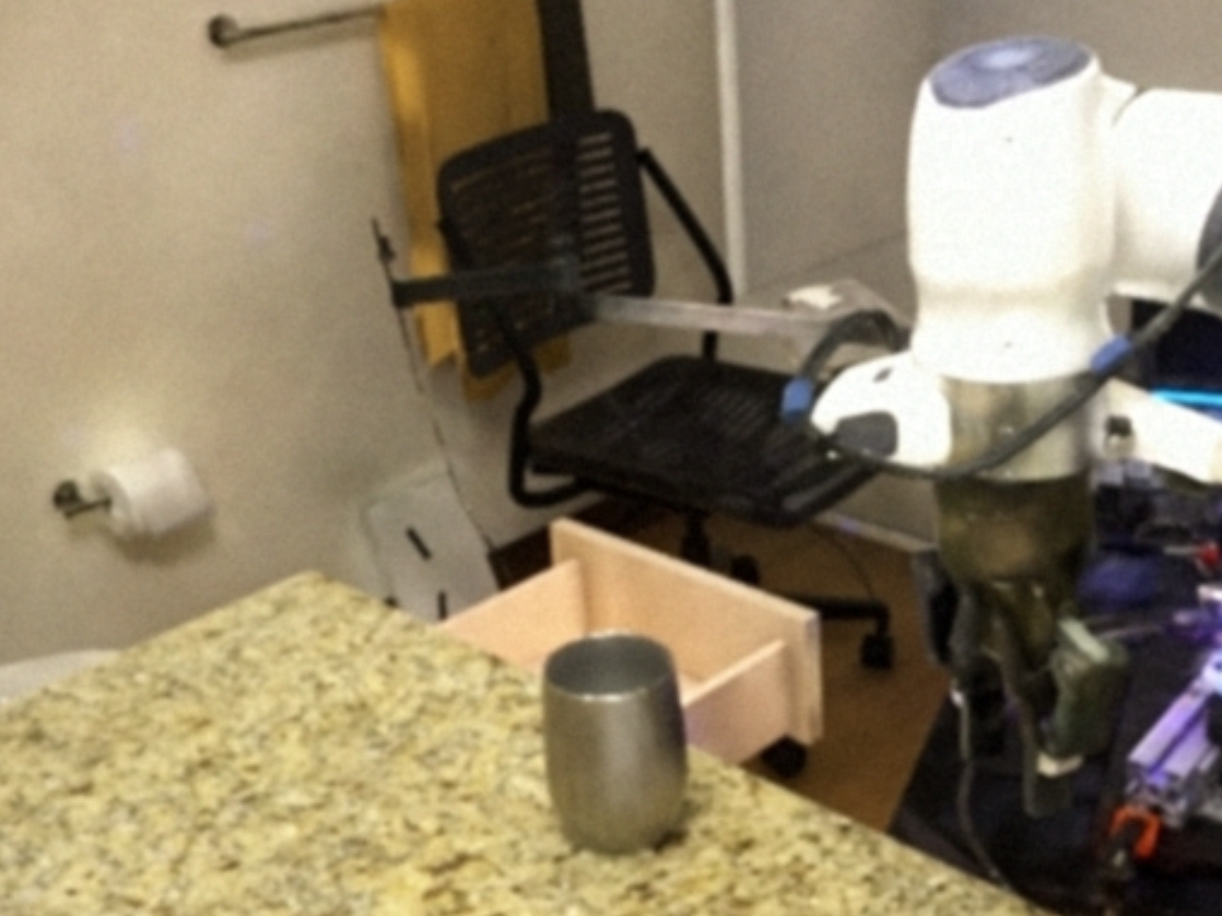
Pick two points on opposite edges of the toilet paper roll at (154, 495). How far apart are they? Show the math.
Physical span ≈ 11.2 cm
Opposite edges: (142, 458), (166, 532)
Span in pixels = √((166 - 142)² + (532 - 458)²) = 78 px
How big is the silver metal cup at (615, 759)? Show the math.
Physical span ≈ 12.7 cm
Opposite edges: (604, 634), (623, 847)
Span in pixels = √((623 - 604)² + (847 - 634)²) = 214 px
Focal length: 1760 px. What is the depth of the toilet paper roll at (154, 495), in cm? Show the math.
Depth = focal length × physical span / span in pixels = 1760 × 11.2 / 78 = 252.7 cm
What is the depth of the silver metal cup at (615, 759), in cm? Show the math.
Depth = focal length × physical span / span in pixels = 1760 × 12.7 / 214 = 104.4 cm
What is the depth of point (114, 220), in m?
2.487
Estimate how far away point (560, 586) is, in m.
1.570
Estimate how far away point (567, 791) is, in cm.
103.6
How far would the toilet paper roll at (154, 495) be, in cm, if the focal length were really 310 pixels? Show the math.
Depth = focal length × physical span / span in pixels = 310 × 11.2 / 78 = 44.5 cm
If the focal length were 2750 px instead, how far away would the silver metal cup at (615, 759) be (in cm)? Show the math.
Depth = focal length × physical span / span in pixels = 2750 × 12.7 / 214 = 163.2 cm
